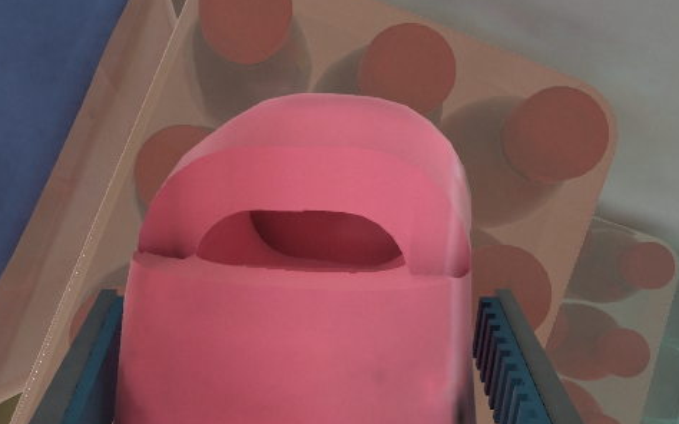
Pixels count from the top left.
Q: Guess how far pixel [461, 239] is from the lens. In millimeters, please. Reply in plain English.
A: Pixel [461, 239] is at a depth of 136mm.
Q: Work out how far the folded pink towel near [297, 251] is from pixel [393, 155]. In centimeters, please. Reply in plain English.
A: The distance separating the folded pink towel near [297, 251] and pixel [393, 155] is roughly 6.6cm.
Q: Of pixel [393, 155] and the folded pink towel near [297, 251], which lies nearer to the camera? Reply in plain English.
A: Comparing how far pixel [393, 155] and the folded pink towel near [297, 251] are from the camera, the nearer is pixel [393, 155].
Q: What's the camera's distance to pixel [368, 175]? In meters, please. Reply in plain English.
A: The camera sees pixel [368, 175] at a depth of 0.135m.
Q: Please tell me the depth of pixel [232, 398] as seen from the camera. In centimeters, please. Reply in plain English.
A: Pixel [232, 398] lies at roughly 11.8cm from the camera.
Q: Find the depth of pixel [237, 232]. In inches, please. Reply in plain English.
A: The estimated depth of pixel [237, 232] from the camera is 6.9in.
